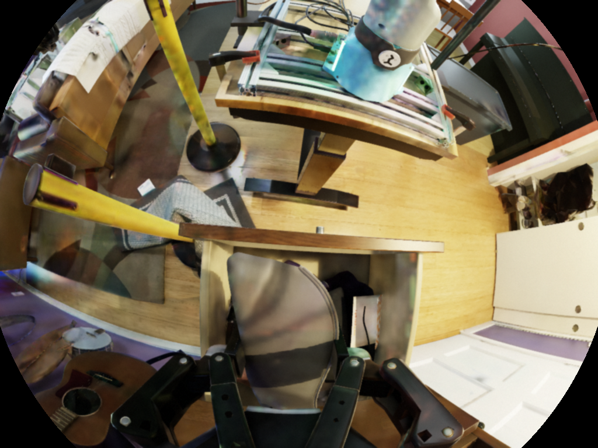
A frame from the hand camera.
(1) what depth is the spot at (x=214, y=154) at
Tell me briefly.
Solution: 116.4 centimetres.
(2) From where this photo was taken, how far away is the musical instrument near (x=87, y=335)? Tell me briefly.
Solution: Maybe 59.4 centimetres.
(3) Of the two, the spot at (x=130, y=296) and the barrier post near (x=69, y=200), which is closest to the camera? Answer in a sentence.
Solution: It looks like the barrier post near (x=69, y=200) is nearer.
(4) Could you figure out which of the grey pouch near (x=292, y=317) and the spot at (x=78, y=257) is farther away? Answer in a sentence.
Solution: It would be the spot at (x=78, y=257).
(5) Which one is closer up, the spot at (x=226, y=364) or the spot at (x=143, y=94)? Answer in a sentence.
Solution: The nearer one is the spot at (x=226, y=364).
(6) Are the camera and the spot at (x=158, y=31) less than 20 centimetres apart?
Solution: No
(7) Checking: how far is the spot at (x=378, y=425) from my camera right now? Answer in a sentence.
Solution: It's 16.0 centimetres away.
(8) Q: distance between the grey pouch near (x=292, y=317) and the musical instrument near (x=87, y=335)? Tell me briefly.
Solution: 122.6 centimetres
